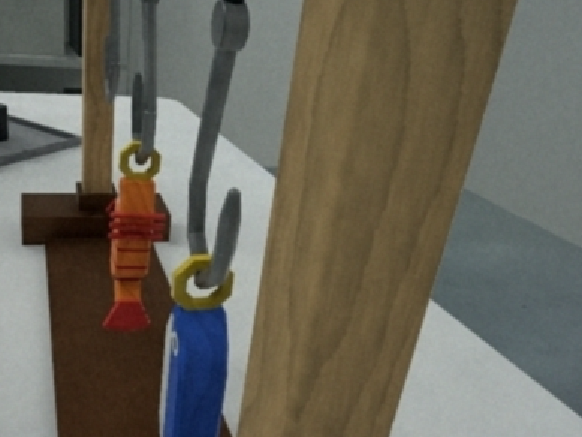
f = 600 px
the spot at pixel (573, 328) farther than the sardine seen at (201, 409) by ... 69.5 inches
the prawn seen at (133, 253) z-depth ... 8.4 inches
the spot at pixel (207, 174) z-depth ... 5.3 inches
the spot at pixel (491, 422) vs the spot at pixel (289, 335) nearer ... the spot at pixel (289, 335)
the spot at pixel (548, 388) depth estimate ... 62.1 inches
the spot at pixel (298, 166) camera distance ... 2.7 inches
